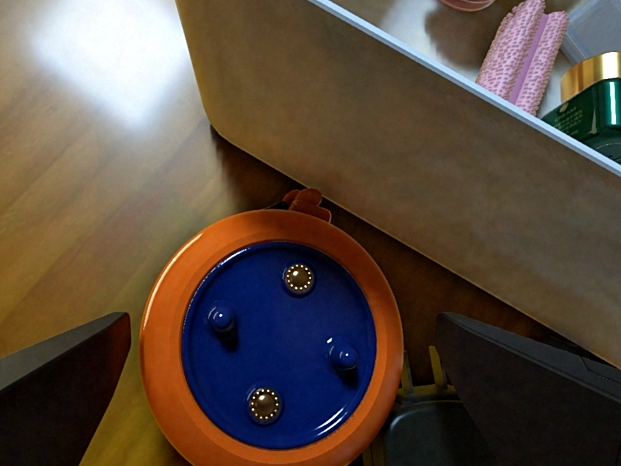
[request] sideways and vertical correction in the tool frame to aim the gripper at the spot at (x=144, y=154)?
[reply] 53 mm left, then 47 mm up
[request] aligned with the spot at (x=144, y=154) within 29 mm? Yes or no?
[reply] no
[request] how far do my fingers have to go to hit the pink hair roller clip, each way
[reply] 113 mm right, then 97 mm up, then 73 mm forward
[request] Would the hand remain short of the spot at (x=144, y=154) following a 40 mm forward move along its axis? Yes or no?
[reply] yes
